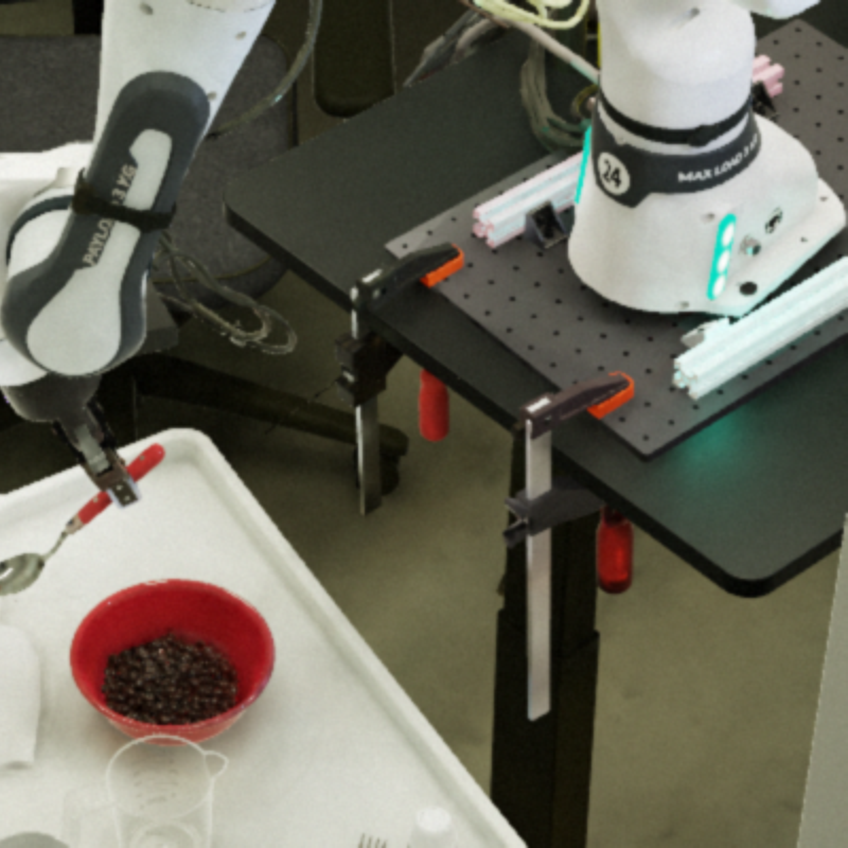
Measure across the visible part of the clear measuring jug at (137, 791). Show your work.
Real size: about 11.4 cm
Edges: (67, 791), (211, 791)
Size in the image = 211 - 67 = 144 px
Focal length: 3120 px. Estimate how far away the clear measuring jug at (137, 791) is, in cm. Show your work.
Distance = focal length * real size / size in the image = 3120 * 11.4 / 144 = 247.0 cm
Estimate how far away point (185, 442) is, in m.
2.695
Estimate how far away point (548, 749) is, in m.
2.726
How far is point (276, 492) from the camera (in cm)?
371.4
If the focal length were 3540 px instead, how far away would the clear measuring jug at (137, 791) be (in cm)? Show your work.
Distance = focal length * real size / size in the image = 3540 * 11.4 / 144 = 280.2 cm
